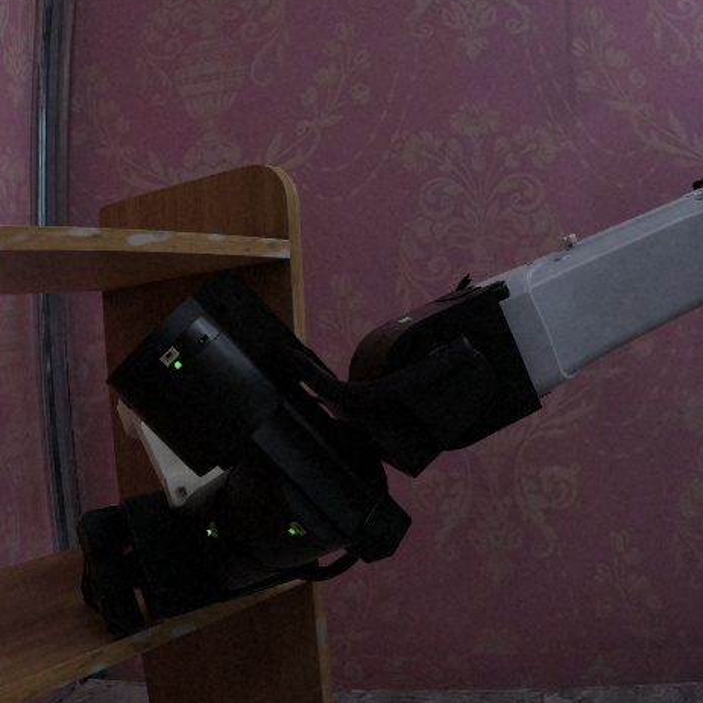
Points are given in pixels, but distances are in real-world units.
| measured distance the spot at x=155, y=155 to the spot at x=491, y=489 | 51.2 centimeters |
| the spot at x=690, y=491 to the spot at x=618, y=353 dist | 16.3 centimeters |
| direct distance the spot at x=160, y=419–the spot at x=252, y=542 | 7.0 centimeters |
